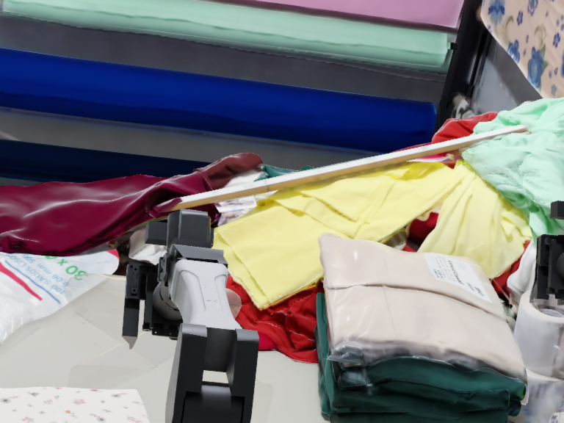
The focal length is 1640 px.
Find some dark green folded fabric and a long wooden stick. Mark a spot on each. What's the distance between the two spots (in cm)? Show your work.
Dark green folded fabric: pixel (443, 382), depth ~ 258.7 cm
Long wooden stick: pixel (255, 186), depth ~ 291.3 cm
Difference across the image ~ 43.5 cm
Depth difference = 291.3 - 258.7 = 32.6 cm
Straight-line distance = sqrt(difference across the image**2 + depth difference**2) = sqrt(43.5**2 + 32.6**2) = 54.4 cm
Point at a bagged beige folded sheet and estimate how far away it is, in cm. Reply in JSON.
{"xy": [374, 291], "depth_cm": 263.7}
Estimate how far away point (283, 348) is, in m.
2.796
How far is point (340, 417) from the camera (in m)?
2.612
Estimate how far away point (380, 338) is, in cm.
256.8
